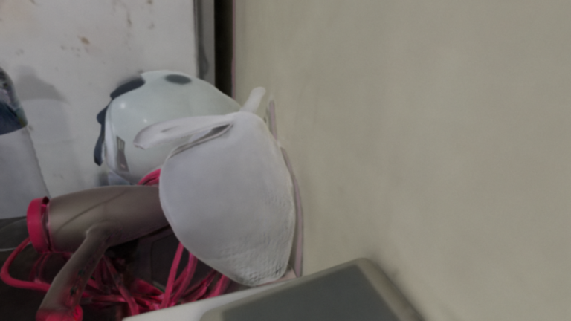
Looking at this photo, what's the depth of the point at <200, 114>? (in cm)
The distance between the lens and the point at <200, 114> is 48.4 cm.
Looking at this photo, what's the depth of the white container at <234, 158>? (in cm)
The distance between the lens and the white container at <234, 158> is 26.7 cm.
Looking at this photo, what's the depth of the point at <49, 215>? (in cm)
The distance between the lens and the point at <49, 215> is 33.2 cm.
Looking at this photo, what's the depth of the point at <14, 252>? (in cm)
The distance between the lens and the point at <14, 252> is 33.9 cm.
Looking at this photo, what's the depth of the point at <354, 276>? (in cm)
The distance between the lens and the point at <354, 276> is 21.3 cm.
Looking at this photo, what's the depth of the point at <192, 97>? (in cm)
The distance between the lens and the point at <192, 97> is 48.6 cm.
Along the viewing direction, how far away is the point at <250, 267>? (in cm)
The point at <250, 267> lies at roughly 28.8 cm from the camera.
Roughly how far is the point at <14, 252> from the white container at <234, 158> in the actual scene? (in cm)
Between the point at <14, 252> and the white container at <234, 158>, the distance is 31.8 cm.
